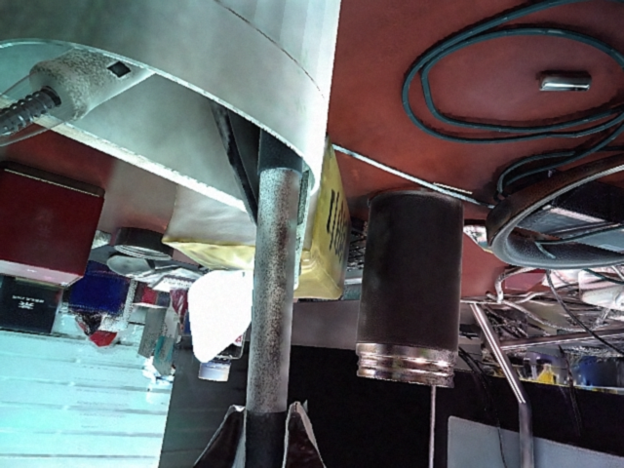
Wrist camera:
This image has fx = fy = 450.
distance camera the point at (110, 322)
Reply in plain English.

I'd say 103.1cm.

Need depth of the pen at (262, 360) from the camera. Reply in plain English.

It's about 9.9cm away.

Where along the depth axis is the black thermos at (416, 245), counting from the camera? Reply in plain English.

That's 34.6cm.

Let me know the depth of the dark grey headphones at (539, 193). Reply in plain English.

I'd estimate 29.5cm.

whats closer to the camera the point at (284, 40) or the point at (111, 91)
Reply in plain English.

The closer one is the point at (111, 91).

